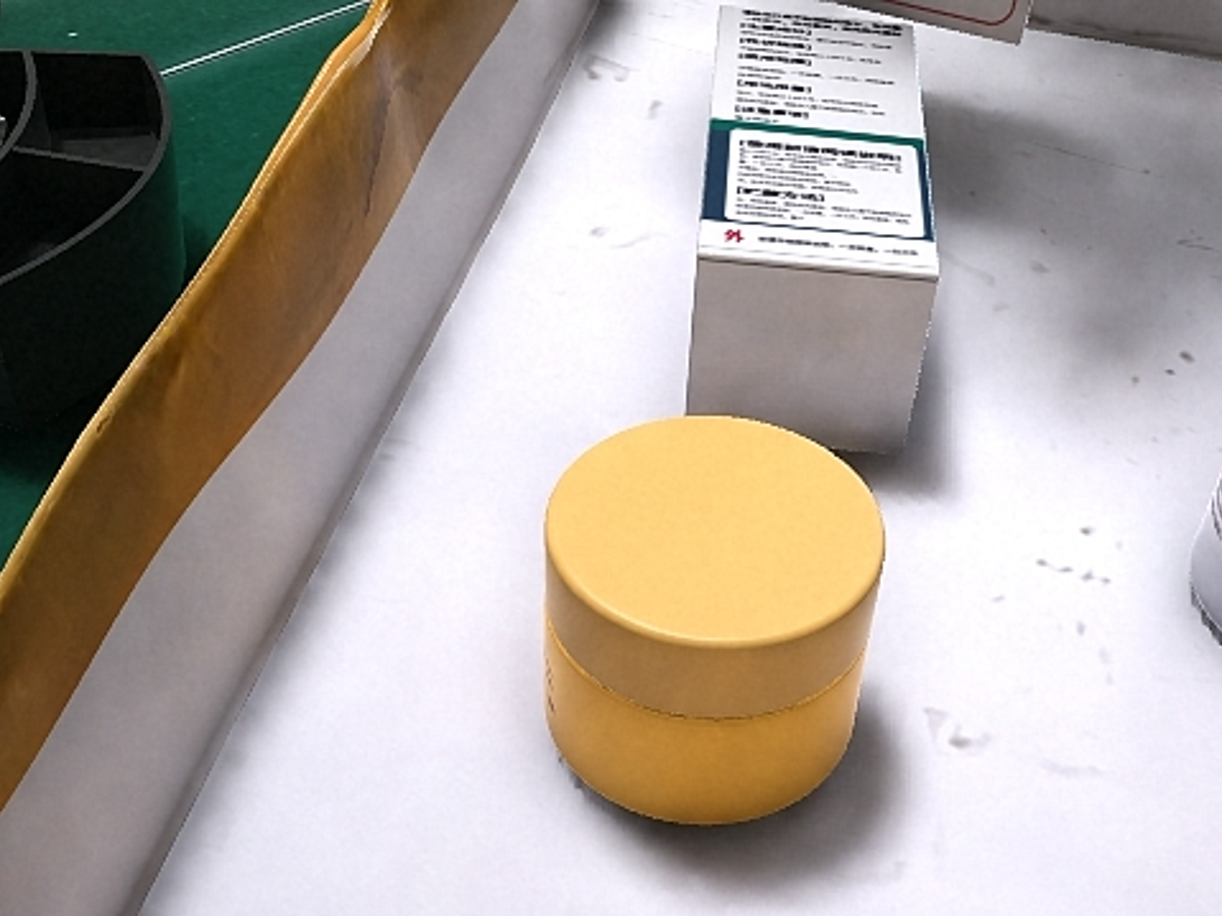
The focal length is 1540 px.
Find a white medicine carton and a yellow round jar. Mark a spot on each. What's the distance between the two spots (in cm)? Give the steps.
White medicine carton: at (766, 340), depth ≈ 22.6 cm
Yellow round jar: at (758, 756), depth ≈ 17.9 cm
Gap across the image ≈ 5.4 cm
Depth gap = 22.6 − 17.9 = 4.7 cm
Straight-line distance = √(gap across the image² + depth gap²) = √(5.4² + 4.7²) = 7.2 cm
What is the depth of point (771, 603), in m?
0.171
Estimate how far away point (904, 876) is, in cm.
18.6
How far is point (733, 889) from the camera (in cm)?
18.2
